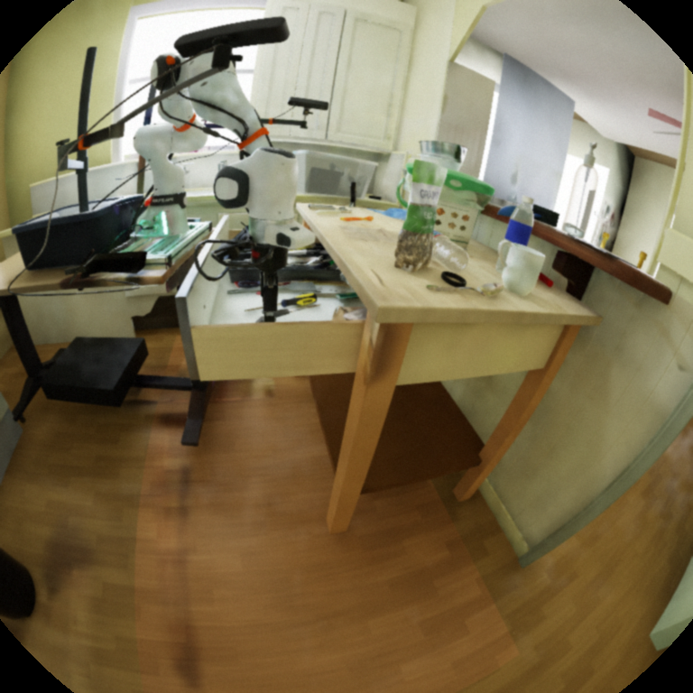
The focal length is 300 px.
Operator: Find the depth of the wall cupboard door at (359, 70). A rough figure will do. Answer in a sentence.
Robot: Seen from the camera, the wall cupboard door at (359, 70) lies at a depth of 130 centimetres.
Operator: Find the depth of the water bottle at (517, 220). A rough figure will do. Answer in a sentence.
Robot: Seen from the camera, the water bottle at (517, 220) lies at a depth of 61 centimetres.
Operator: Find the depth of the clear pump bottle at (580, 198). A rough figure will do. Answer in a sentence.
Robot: Seen from the camera, the clear pump bottle at (580, 198) lies at a depth of 53 centimetres.
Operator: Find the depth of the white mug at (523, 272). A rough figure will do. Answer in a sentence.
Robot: Seen from the camera, the white mug at (523, 272) lies at a depth of 53 centimetres.
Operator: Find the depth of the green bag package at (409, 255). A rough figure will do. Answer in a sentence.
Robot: Seen from the camera, the green bag package at (409, 255) lies at a depth of 54 centimetres.
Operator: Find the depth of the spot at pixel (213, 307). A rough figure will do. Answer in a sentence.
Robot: Seen from the camera, the spot at pixel (213, 307) lies at a depth of 74 centimetres.
